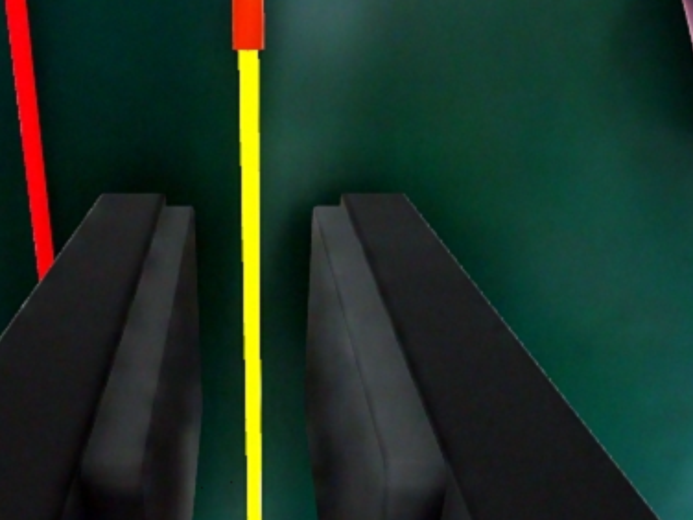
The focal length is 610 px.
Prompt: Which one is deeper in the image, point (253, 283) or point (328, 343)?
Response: Point (253, 283)

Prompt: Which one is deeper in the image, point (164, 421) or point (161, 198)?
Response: Point (161, 198)

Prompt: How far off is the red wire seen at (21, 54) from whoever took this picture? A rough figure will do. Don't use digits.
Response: Six centimetres

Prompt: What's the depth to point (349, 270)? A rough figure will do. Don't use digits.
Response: Five centimetres

